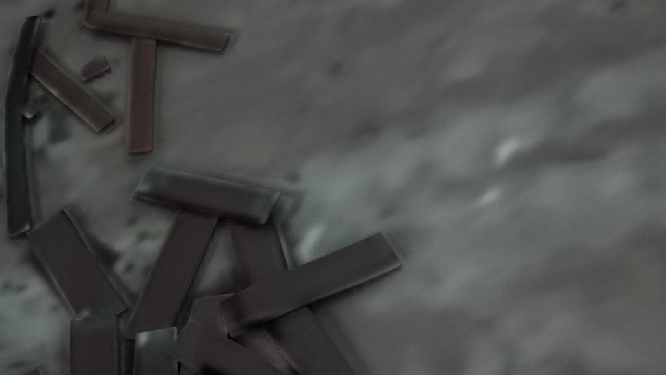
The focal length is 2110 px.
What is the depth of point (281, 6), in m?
0.91
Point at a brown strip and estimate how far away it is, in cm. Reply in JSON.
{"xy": [220, 42], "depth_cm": 90.6}
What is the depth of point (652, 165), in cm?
82.0
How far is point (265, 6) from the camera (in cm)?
91.6
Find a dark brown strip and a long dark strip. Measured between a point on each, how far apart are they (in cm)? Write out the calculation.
Dark brown strip: pixel (339, 275), depth ≈ 81.4 cm
Long dark strip: pixel (15, 181), depth ≈ 88.2 cm
Difference in the image plane ≈ 14.0 cm
Depth difference = 88.2 − 81.4 = 6.8 cm
Straight-line distance = √(difference in the image plane² + depth difference²) = √(14.0² + 6.8²) = 15.6 cm
